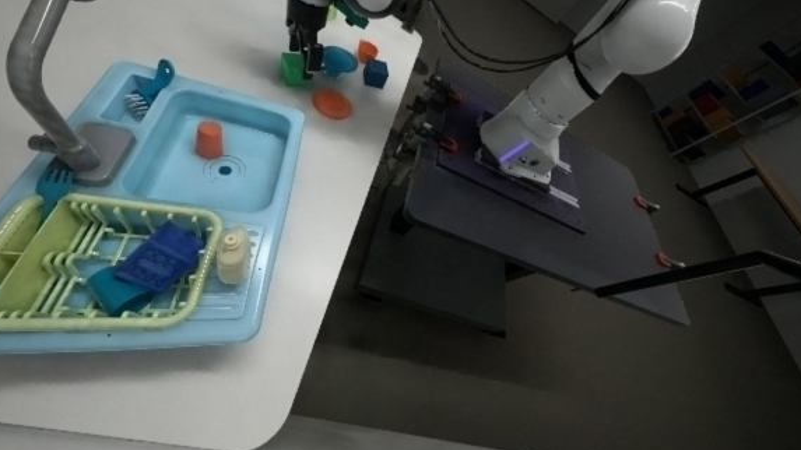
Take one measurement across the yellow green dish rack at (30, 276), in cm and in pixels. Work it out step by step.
Actual span ≈ 15.2 cm
Edge pixels: (99, 195), (101, 329)
Span in pixels = √((101 - 99)² + (329 - 195)²) = 134 px
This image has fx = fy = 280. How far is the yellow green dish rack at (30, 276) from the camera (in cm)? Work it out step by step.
Distance from the camera = focal length · actual span / span in pixels = 280 · 15.2 / 134 = 31.8 cm
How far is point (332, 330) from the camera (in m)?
1.041
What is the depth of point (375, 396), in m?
1.006
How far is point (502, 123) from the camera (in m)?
0.630
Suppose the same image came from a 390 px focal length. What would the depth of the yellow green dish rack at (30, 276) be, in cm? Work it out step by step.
Distance from the camera = focal length · actual span / span in pixels = 390 · 15.2 / 134 = 44.2 cm
